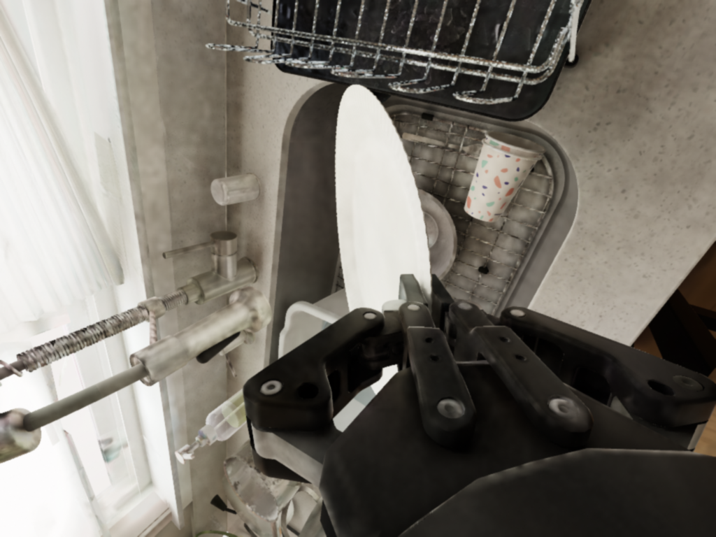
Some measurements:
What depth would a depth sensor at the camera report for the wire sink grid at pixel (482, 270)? ~60.4 cm
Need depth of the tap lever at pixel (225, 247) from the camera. ~53.2 cm
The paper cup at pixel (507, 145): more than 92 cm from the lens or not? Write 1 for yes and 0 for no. 0
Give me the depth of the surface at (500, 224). ~58.4 cm
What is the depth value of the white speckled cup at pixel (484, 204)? ~50.2 cm
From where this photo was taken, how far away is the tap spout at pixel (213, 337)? ~31.0 cm
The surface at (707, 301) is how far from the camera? ~97.5 cm
